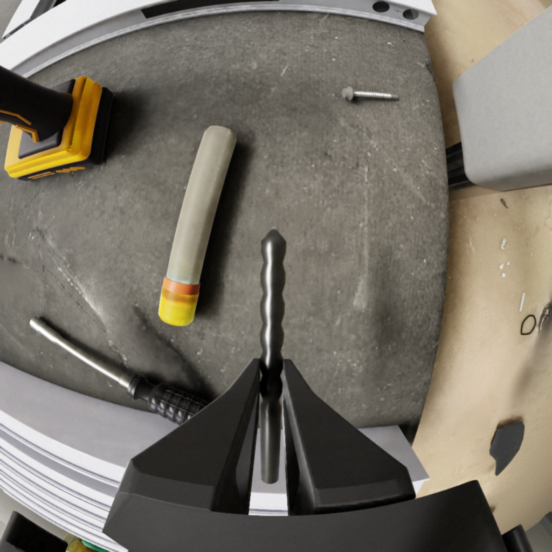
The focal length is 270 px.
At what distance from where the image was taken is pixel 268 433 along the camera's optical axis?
0.358 feet

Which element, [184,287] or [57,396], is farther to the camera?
[57,396]

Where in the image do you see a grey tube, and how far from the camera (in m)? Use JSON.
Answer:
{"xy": [184, 301], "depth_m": 0.186}

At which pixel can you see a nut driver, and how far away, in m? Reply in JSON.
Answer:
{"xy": [181, 408], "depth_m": 0.199}

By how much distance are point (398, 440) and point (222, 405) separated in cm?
22.8

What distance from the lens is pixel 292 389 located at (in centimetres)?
7.9

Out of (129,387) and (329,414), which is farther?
(129,387)

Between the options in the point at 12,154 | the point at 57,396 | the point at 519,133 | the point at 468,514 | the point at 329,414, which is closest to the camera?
the point at 468,514

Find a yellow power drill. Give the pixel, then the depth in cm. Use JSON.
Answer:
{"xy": [52, 131], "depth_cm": 13.8}

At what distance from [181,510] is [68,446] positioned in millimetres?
228

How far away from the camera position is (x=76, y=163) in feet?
0.585

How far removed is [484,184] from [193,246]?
362mm

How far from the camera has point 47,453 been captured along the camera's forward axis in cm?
15.6

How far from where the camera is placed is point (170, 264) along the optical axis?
18.6 centimetres

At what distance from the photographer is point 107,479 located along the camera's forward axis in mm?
156

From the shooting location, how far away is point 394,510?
0.030 meters

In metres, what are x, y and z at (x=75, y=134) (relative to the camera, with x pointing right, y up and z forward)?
(-0.157, 0.111, 0.151)

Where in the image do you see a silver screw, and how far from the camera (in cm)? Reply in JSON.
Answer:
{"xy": [345, 94], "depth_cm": 18.0}

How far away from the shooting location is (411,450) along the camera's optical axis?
7.47 inches

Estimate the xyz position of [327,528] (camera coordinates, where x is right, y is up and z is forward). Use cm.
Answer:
(0.8, -4.0, 2.9)

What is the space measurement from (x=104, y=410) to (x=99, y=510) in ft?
0.421
